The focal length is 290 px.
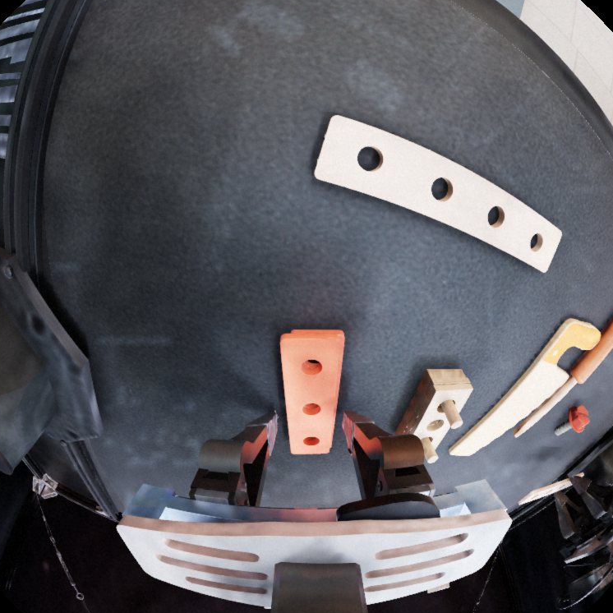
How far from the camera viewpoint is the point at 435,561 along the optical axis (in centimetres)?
7.1

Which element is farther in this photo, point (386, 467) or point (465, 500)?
point (386, 467)

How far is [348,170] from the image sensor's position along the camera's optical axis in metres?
0.109

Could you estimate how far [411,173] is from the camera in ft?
0.359

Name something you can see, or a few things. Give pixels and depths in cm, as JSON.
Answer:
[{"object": "perforated block", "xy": [296, 384], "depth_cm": 15.9}, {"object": "orange-red screwdriver", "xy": [599, 354], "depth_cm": 15.7}, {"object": "light wooden plank", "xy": [458, 209], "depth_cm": 11.7}, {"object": "red headed screw", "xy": [575, 414], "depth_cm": 20.4}, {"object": "small block", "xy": [435, 375], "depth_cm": 16.6}, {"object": "toy saw", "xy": [542, 374], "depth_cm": 17.3}]

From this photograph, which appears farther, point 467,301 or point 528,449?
point 528,449

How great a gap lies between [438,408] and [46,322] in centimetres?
25.5

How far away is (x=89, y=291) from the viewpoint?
13.9 centimetres

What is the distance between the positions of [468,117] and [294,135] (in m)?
0.084

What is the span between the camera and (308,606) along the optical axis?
50mm

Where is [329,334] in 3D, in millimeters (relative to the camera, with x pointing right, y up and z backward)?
(12, -15, -147)

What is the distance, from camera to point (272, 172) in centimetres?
11.4

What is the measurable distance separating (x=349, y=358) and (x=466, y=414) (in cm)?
12.7

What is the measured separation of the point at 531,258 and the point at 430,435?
13.5 centimetres

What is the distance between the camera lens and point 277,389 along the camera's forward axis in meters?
0.177

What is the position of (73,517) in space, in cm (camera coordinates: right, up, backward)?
(-44.9, -40.7, -30.9)

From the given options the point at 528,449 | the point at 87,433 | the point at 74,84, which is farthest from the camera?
the point at 528,449

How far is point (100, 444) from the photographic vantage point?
0.227 metres
